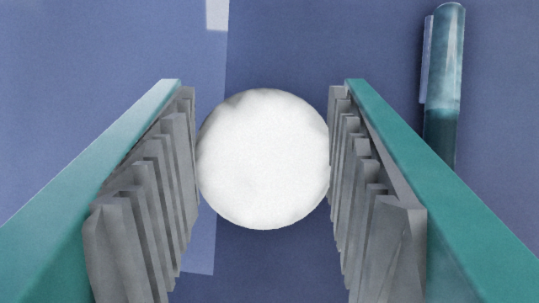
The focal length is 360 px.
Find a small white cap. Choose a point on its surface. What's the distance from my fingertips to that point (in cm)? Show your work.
Where the fingertips would meet: at (263, 132), depth ≈ 8.0 cm
Small white cap: at (286, 144), depth ≈ 7.4 cm
Ahead = object depth - fingertip depth = 7.4 - 8.0 = -0.6 cm
Right of the fingertips ≈ 0.5 cm
Down from the fingertips ≈ 0.3 cm
Distance = sqrt(ahead^2 + right^2 + down^2) = sqrt((-0.6)^2 + 0.5^2 + 0.3^2) = 0.8 cm
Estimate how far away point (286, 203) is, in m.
0.073
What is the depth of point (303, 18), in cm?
11.6
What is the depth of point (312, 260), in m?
0.106
